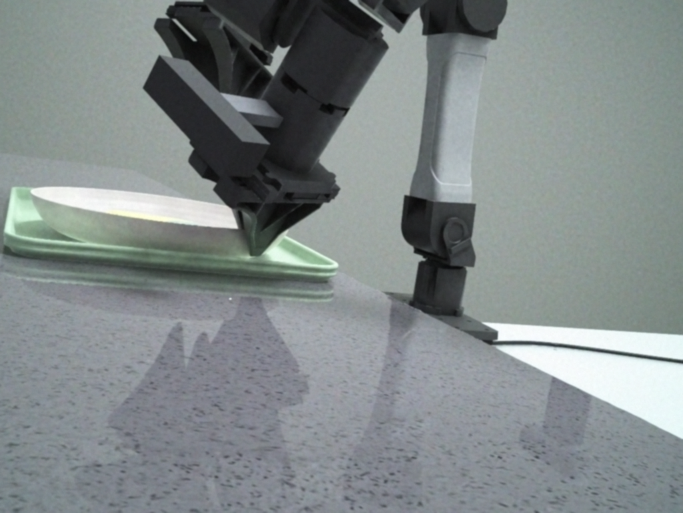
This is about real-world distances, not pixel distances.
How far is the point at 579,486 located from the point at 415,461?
0.199 ft

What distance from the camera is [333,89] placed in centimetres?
52.1

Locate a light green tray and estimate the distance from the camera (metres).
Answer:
(295, 256), 0.743 metres

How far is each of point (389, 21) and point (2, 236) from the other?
0.349 metres

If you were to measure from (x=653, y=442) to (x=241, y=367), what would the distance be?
0.625 feet

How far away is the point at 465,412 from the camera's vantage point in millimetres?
358

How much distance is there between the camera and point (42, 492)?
0.223 m

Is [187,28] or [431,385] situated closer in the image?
[431,385]

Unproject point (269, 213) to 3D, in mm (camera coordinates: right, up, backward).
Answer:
(-55, 33, -605)

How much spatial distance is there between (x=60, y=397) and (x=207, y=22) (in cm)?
51.2

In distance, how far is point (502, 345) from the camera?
0.970 m

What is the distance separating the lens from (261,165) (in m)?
0.534

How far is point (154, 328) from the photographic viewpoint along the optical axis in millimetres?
420

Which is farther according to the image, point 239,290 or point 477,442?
point 239,290

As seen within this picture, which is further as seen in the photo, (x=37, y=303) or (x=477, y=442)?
(x=37, y=303)

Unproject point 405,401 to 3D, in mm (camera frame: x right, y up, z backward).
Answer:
(29, -66, -360)

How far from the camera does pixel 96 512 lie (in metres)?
0.217

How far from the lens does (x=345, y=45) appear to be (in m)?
0.506
